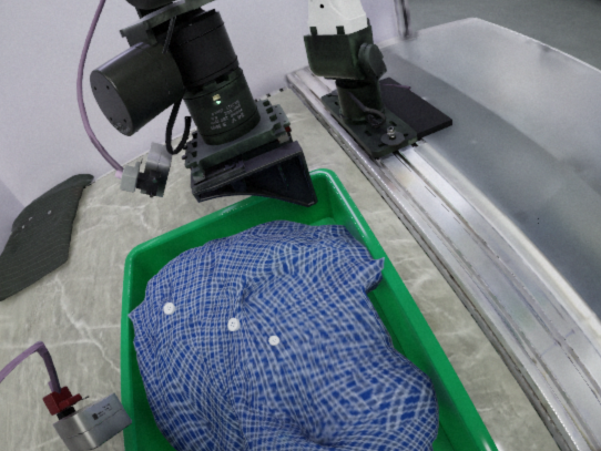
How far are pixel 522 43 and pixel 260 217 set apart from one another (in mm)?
683

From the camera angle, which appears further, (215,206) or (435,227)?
(215,206)

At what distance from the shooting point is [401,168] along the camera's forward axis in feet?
1.389

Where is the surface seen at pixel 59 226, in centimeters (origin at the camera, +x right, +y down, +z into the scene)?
(-44.5, 0.5, 53.8)

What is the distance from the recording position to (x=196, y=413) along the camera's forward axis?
0.249 meters

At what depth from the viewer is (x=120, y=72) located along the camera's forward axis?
19.3 cm

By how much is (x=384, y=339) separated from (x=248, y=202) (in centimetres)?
19.5

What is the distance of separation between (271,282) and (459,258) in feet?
0.626

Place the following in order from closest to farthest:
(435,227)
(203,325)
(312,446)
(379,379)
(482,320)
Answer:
(312,446)
(379,379)
(203,325)
(482,320)
(435,227)

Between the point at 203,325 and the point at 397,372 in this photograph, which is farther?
the point at 203,325

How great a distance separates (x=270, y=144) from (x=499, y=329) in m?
0.285

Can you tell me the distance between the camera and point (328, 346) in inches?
9.38

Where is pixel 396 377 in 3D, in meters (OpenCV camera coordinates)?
(0.064, 0.102, 0.213)

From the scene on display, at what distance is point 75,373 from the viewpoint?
34.4cm

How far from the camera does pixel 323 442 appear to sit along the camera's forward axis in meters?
0.190

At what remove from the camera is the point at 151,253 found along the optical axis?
36.5cm

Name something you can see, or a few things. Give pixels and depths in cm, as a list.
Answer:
- blue checkered shirt (263, 397): 22.2 cm

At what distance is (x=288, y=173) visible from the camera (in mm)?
322
